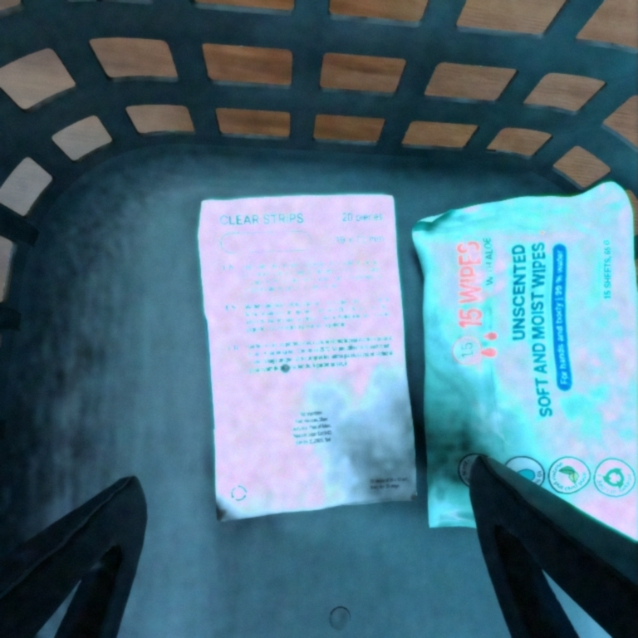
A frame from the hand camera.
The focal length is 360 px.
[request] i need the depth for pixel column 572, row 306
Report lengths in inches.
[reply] I'd estimate 5.0 in.
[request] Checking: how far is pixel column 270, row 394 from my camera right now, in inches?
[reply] Close to 4.6 in.
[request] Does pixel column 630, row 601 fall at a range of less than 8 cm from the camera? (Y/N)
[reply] Y
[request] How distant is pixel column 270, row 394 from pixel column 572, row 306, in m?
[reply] About 0.108 m.
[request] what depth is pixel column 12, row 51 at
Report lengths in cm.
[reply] It's roughly 9.3 cm from the lens.
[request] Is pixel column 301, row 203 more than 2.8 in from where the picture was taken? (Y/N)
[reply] Y
